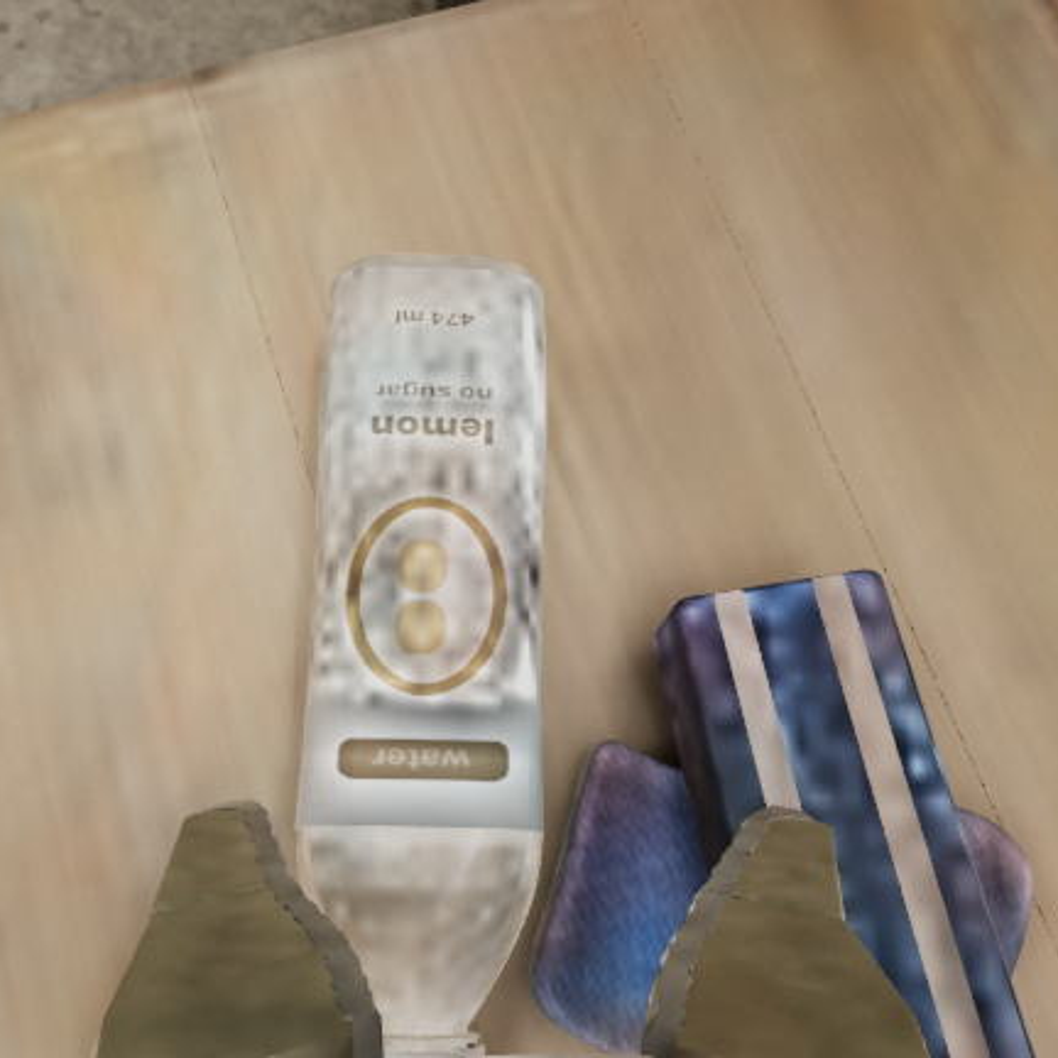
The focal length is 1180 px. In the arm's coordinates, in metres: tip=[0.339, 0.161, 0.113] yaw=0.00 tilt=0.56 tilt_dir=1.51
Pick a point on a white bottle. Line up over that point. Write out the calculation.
White bottle: pixel (444, 706)
Where the gripper would land: (496, 858)
Gap right in the image ≈ -0.012 m
Gap up in the image ≈ 0.034 m
Image right, in the arm's axes = (cos(yaw), sin(yaw)) = (cos(0.00), sin(0.00)) = (1.000, 0.000)
Image up, in the arm's axes = (-sin(yaw), cos(yaw)) = (0.000, 1.000)
Move = gap right × image right + gap up × image up = -0.012 × (1.000, 0.000) + 0.034 × (0.000, 1.000) = (-0.012, 0.034) m
New position = tip + move = (0.339, 0.161) + (-0.012, 0.034) = (0.327, 0.195) m
Distance to move = √((-0.012)² + 0.034²) = 0.036 m
Lined up already (within 0.02 m)? 0.036 ≥ 0.02, so no
